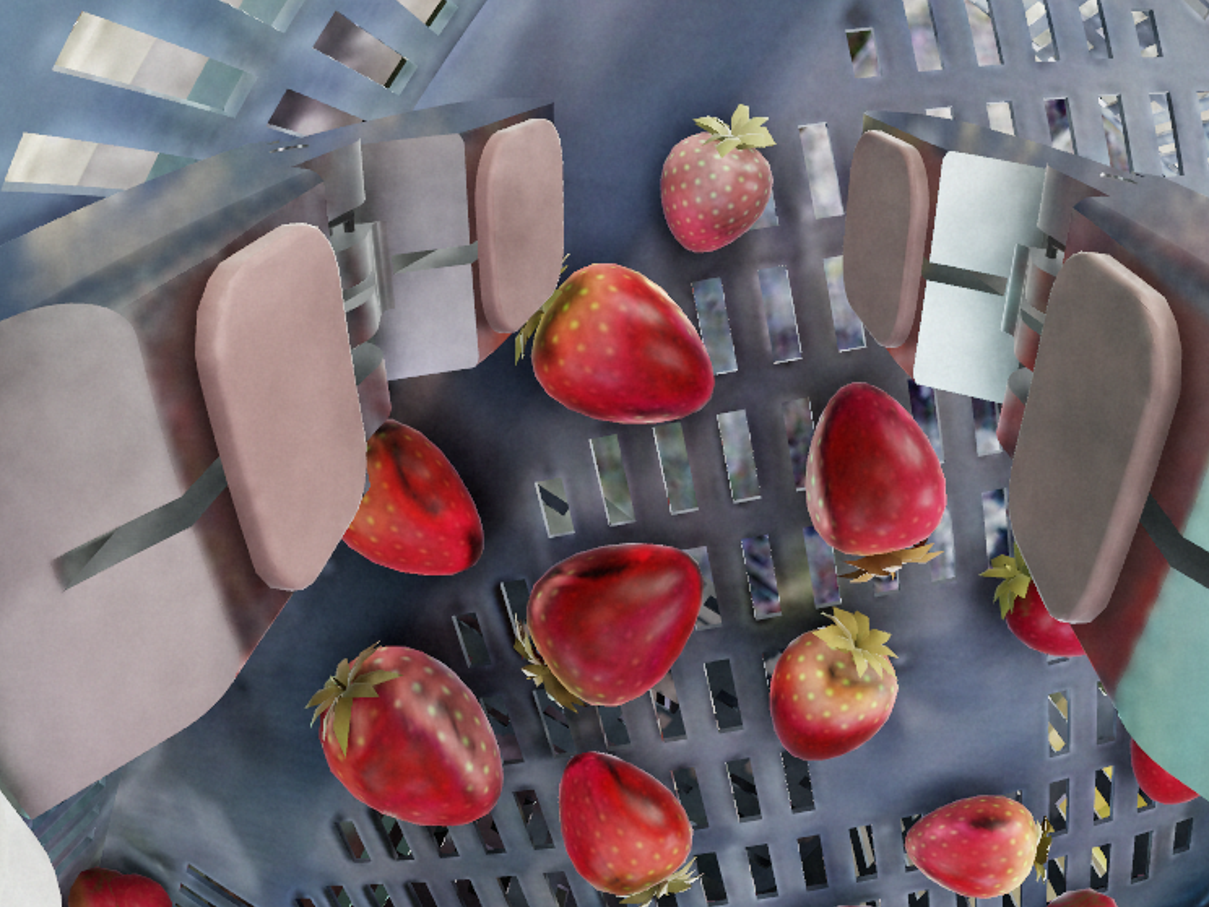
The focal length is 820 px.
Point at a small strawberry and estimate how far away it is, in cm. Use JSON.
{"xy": [707, 187], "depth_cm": 14.8}
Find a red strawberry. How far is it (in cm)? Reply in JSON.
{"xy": [621, 324], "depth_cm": 14.8}
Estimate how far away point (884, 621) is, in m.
0.19
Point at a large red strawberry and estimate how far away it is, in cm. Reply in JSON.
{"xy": [431, 740], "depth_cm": 16.2}
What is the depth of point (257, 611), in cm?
6.1
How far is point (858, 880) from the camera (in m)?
0.21
